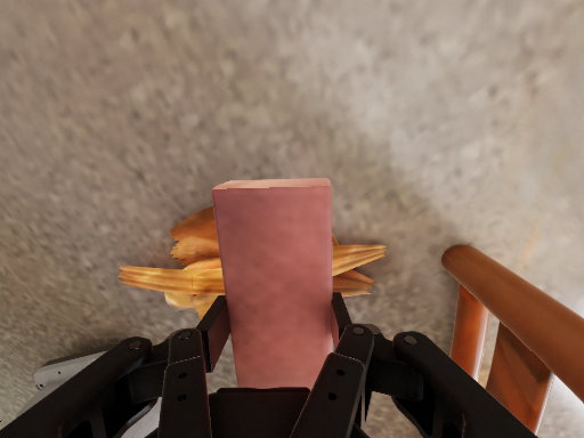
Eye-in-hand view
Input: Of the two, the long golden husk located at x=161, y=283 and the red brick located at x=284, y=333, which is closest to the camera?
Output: red brick
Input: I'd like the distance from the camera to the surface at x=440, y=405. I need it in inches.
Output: 3.1
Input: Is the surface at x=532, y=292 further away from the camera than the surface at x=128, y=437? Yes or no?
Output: No
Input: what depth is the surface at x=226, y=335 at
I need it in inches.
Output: 5.6
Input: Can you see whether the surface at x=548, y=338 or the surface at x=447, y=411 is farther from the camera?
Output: surface at x=548, y=338
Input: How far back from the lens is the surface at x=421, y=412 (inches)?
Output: 3.7
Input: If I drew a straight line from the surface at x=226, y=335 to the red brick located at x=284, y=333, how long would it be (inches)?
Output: 1.3
